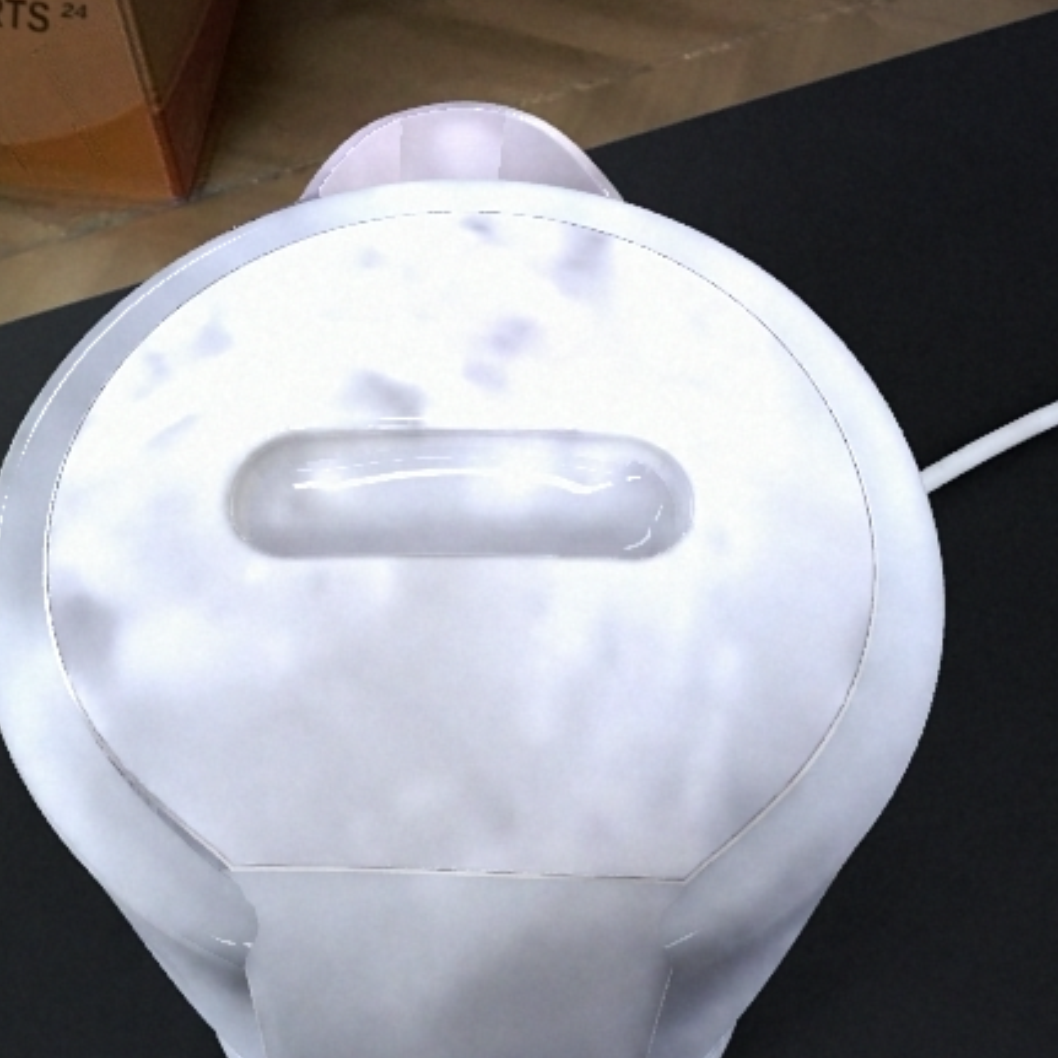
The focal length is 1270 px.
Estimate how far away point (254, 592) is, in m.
0.151
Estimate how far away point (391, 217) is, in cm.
18.2
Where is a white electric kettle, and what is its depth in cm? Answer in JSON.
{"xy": [374, 791], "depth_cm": 14.3}
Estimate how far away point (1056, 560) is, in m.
0.365
